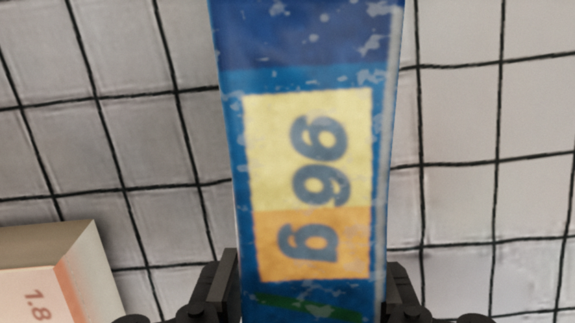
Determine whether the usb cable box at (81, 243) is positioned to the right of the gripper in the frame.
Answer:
Nope
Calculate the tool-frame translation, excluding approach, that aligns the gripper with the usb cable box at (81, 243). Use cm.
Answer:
Left: 11.2 centimetres; down: 1.8 centimetres
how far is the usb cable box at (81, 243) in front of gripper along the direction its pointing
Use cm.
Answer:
~5.7 centimetres
